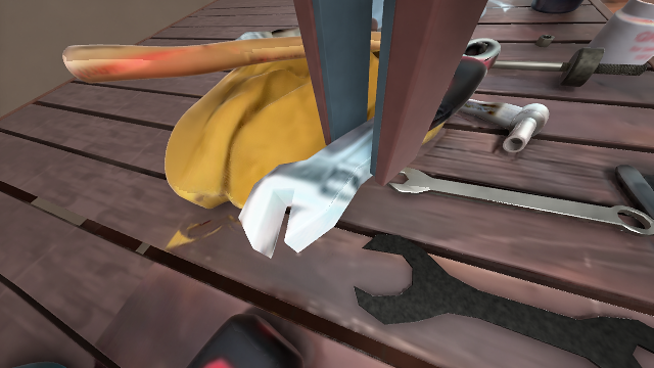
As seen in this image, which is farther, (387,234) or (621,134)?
(621,134)

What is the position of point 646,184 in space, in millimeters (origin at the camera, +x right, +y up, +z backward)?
(239, 0, -152)

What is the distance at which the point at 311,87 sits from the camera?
0.175 m

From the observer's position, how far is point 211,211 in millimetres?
193

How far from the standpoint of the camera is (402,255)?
0.149 metres

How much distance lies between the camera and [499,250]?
144 mm

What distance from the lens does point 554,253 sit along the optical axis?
13.9 centimetres

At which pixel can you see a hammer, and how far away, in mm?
[173,64], 132 mm

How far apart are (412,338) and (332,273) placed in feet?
0.200

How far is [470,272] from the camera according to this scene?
13.9cm

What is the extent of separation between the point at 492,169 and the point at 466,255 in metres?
0.089

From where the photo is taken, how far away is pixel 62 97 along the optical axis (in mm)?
379

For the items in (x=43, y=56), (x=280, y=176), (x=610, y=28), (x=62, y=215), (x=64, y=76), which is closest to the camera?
(x=280, y=176)

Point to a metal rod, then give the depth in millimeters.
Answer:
[572, 73], 214 millimeters

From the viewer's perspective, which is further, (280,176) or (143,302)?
(143,302)

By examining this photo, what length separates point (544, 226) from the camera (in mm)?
150

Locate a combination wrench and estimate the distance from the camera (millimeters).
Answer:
(566,208), 149 millimeters

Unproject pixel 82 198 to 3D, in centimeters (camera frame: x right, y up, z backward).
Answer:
(-26.9, -1.6, -22.2)

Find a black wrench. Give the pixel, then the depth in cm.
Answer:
[599,347], 10.9 cm

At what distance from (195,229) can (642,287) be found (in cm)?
31.7

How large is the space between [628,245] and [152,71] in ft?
1.101

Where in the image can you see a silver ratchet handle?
(502, 112)
